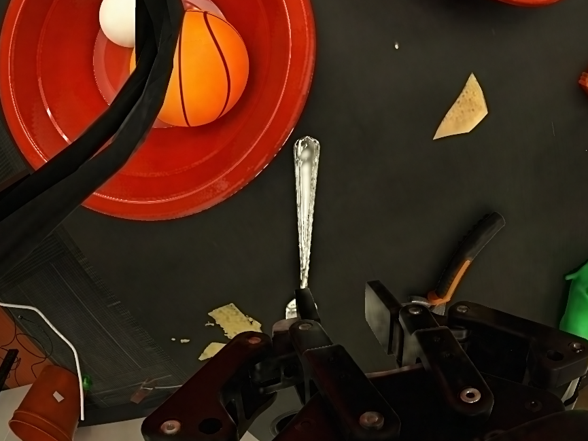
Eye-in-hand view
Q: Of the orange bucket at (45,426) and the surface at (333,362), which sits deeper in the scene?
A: orange bucket at (45,426)
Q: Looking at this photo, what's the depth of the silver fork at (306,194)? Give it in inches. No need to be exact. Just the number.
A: 9
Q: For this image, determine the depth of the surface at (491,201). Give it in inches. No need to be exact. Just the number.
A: 10
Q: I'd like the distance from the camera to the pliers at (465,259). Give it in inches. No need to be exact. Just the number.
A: 10
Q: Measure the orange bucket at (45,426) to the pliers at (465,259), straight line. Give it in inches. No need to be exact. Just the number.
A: 64
